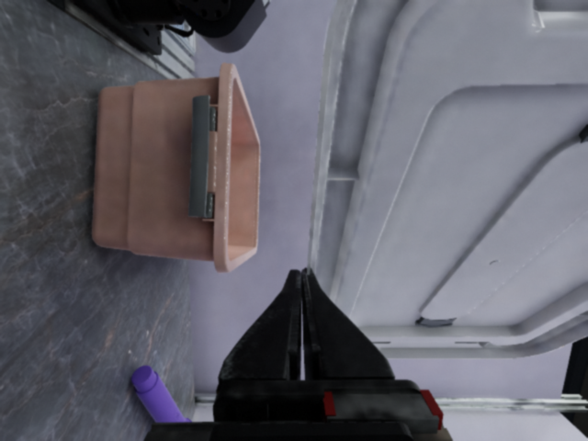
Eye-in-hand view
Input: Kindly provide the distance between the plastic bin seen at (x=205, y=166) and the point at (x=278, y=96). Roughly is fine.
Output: about 43 cm
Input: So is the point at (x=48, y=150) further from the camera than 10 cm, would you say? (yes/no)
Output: yes
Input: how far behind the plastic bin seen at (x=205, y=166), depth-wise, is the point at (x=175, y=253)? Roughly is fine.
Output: about 4 cm
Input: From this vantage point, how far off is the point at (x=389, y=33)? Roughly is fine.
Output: about 8 cm
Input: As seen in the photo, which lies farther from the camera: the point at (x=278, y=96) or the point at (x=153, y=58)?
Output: the point at (x=278, y=96)
